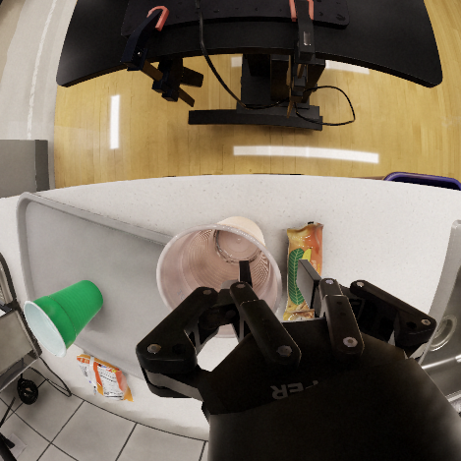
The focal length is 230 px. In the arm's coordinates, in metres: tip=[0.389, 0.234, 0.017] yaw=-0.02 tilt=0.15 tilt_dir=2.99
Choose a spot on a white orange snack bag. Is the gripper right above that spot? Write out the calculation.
White orange snack bag: pixel (108, 375)
Going straight down, the gripper lands at: (272, 267)
Error right in the picture: about -0.287 m
Error up in the picture: about -0.279 m
Picture right, in the arm's axes = (cos(yaw), sin(yaw)) = (cos(-0.02), sin(-0.02)) = (1.000, -0.020)
Picture up, in the arm's axes = (-sin(yaw), cos(yaw)) = (0.020, 1.000)
Move = error right * picture right + error up * picture up = -0.287 * (1.000, -0.020) + (-0.279) * (0.020, 1.000) = (-0.293, -0.273) m
Goal = tip + move = (0.389, 0.234) + (-0.293, -0.273) = (0.096, -0.039) m
Length of the move = sqrt((-0.293)^2 + (-0.273)^2) = 0.400 m
Lined up (within 0.02 m)? 0.400 >= 0.02, so no
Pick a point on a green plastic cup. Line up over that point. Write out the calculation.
Green plastic cup: pixel (46, 312)
Going straight down, the gripper lands at: (272, 267)
Error right in the picture: about -0.267 m
Error up in the picture: about -0.074 m
Picture right, in the arm's axes = (cos(yaw), sin(yaw)) = (cos(-0.02), sin(-0.02)) = (1.000, -0.020)
Picture up, in the arm's axes = (-sin(yaw), cos(yaw)) = (0.020, 1.000)
Move = error right * picture right + error up * picture up = -0.267 * (1.000, -0.020) + (-0.074) * (0.020, 1.000) = (-0.268, -0.069) m
Goal = tip + move = (0.389, 0.234) + (-0.268, -0.069) = (0.121, 0.165) m
Length of the move = sqrt((-0.268)^2 + (-0.069)^2) = 0.277 m
Lined up already (within 0.02 m)? 0.277 >= 0.02, so no
